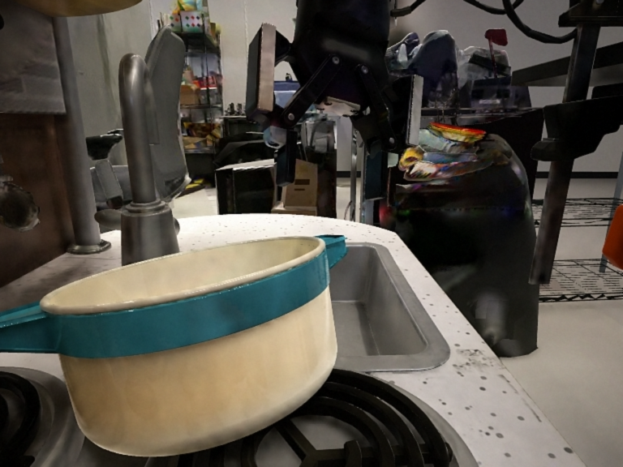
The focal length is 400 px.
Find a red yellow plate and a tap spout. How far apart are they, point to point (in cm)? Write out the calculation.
Red yellow plate: pixel (459, 128), depth ~ 107.8 cm
Tap spout: pixel (131, 69), depth ~ 30.6 cm
Offset across the image ~ 56.3 cm
Depth offset = 107.8 - 30.6 = 77.2 cm
Total distance = sqrt(offset across the image**2 + depth offset**2) = sqrt(56.3**2 + 77.2**2) = 95.5 cm
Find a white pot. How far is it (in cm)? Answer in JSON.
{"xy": [181, 380], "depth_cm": 13.1}
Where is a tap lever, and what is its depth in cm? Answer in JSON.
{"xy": [104, 216], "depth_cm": 36.8}
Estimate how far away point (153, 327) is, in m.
0.13
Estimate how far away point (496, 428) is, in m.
0.19
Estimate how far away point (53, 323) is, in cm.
13.9
